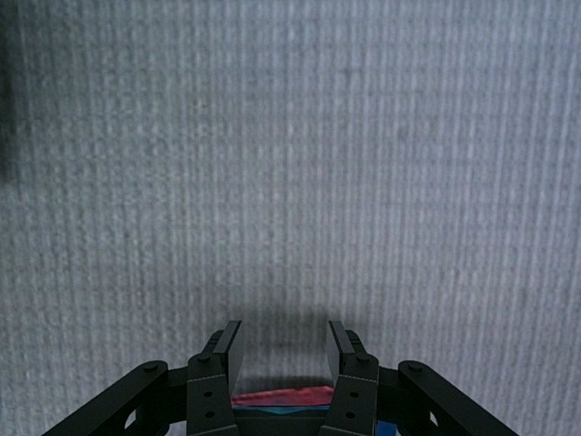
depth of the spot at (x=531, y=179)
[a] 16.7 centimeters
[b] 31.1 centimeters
a
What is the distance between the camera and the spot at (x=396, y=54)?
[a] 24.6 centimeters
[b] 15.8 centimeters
b
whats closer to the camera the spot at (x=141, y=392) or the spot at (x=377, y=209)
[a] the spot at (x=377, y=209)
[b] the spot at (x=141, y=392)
b
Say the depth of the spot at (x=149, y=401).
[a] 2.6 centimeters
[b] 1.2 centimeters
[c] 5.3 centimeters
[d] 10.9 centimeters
d
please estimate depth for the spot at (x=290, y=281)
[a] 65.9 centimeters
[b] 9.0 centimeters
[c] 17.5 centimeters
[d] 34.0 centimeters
c
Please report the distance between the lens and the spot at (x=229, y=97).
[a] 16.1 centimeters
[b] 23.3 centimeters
a
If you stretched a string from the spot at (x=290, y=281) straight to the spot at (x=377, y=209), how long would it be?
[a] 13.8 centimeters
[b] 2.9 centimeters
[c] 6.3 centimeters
c
